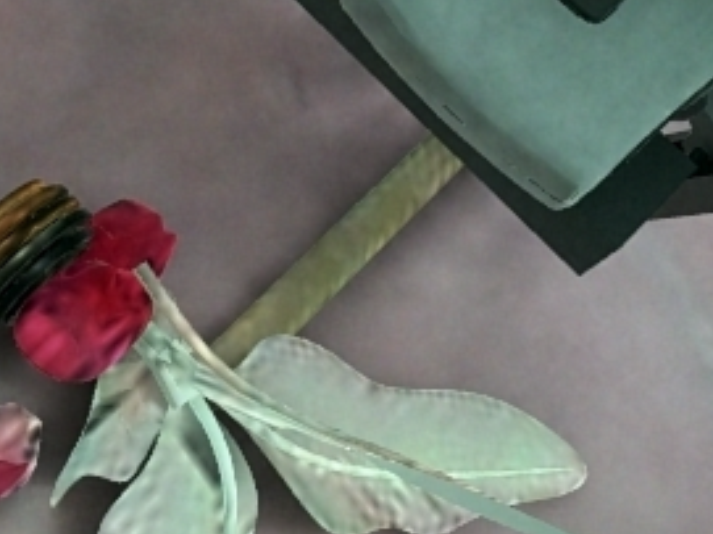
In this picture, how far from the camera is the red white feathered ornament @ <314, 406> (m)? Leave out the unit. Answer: 0.464
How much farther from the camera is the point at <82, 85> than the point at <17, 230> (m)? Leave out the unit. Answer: 0.074
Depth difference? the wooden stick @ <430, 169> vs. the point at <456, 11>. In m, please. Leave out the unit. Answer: 0.201
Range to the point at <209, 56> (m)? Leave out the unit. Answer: 0.515
